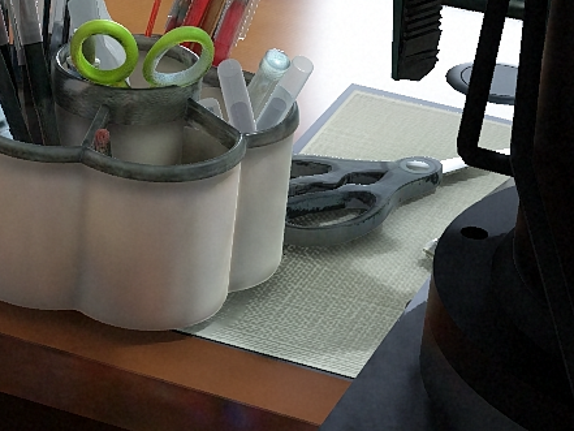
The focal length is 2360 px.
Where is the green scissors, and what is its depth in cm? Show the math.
Pixel: (94, 73)
Opposite edges: (70, 43), (137, 60)
Span in pixels = √((137 − 70)² + (60 − 43)²) = 69 px
Real span ≈ 3.1 cm
Distance from the camera = focal length × real span ÷ span in pixels = 2360 × 3.1 ÷ 69 = 106.0 cm
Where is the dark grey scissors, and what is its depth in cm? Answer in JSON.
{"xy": [331, 184], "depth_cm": 118.6}
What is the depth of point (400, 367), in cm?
53.6
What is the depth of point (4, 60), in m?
1.07
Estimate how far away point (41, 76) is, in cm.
106.7
